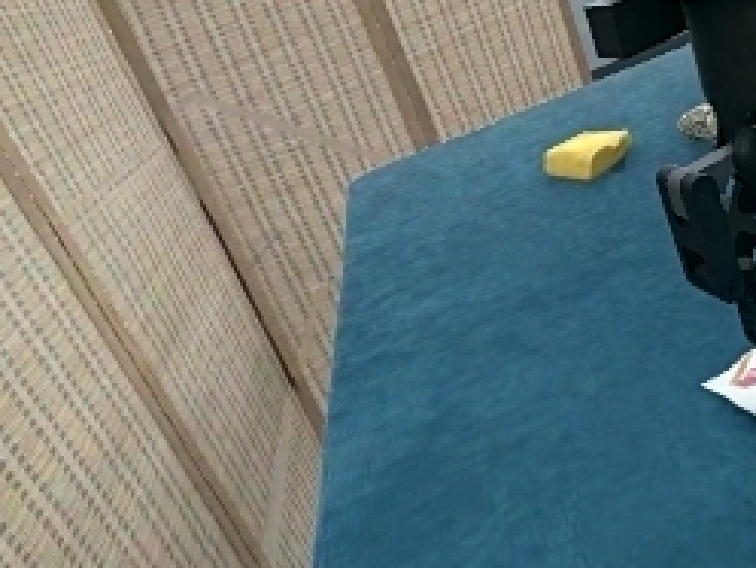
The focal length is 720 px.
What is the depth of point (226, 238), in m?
1.389
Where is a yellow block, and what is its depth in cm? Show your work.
Position in the image: (575, 150)
Edges: (547, 163), (625, 151)
Size in the image = √((625 - 547)² + (163 - 151)²) = 79 px
Actual size ≈ 9.8 cm
Depth = focal length × actual size / size in the image = 720 × 9.8 / 79 = 89.3 cm
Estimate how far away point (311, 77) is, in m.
1.430
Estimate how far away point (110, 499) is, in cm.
74.3
